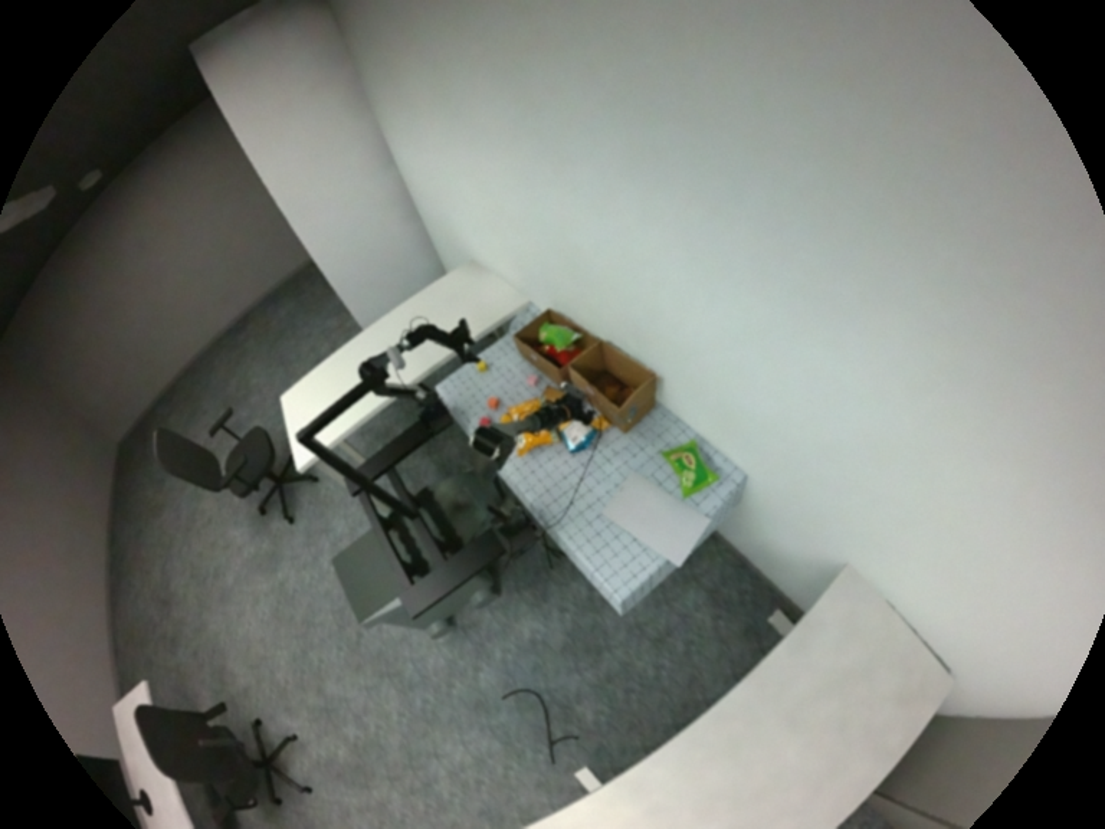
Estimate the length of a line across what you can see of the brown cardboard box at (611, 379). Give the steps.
Physical size ~ 33.5 cm
Endpoints: (581, 354), (649, 411)
Size in the image = sqrt((649 - 581)**2 + (411 - 354)**2) = 89 px
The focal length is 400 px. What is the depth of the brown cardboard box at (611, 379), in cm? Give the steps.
Depth = focal length * physical size / size in the image = 400 * 33.5 / 89 = 150.6 cm
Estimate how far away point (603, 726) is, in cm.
151.8
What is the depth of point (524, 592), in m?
1.964
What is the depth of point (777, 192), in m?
0.575
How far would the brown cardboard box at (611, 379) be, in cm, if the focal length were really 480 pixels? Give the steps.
Depth = focal length * physical size / size in the image = 480 * 33.5 / 89 = 180.7 cm
